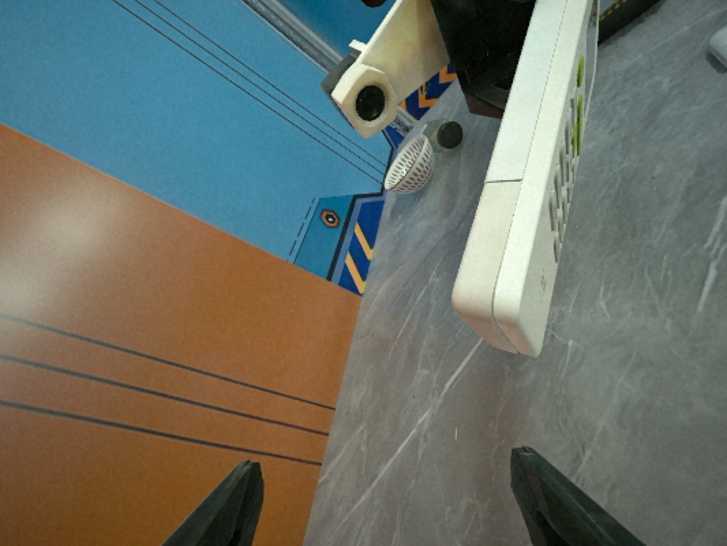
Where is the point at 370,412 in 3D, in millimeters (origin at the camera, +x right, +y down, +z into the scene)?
(11, 178, 367)

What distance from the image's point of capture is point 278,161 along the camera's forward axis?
583 millimetres

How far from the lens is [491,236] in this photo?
6.9cm

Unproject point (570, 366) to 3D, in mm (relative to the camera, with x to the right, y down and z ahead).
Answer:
(144, 64, 192)

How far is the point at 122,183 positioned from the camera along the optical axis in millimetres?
422

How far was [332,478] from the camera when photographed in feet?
1.237

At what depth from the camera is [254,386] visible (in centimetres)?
40.8

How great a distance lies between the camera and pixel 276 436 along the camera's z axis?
0.399m

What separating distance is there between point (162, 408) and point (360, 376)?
24.5 cm

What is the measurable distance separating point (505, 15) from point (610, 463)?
0.257 m

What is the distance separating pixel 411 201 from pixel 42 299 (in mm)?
530

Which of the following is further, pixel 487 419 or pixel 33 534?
pixel 33 534

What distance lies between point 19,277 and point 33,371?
0.345ft

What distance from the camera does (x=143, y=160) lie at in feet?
1.474

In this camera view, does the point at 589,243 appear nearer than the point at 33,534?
Yes

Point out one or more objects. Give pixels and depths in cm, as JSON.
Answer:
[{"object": "white bowl", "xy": [420, 161], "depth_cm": 47.4}]

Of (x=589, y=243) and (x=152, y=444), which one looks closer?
(x=589, y=243)

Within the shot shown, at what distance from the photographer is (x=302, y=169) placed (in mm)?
607
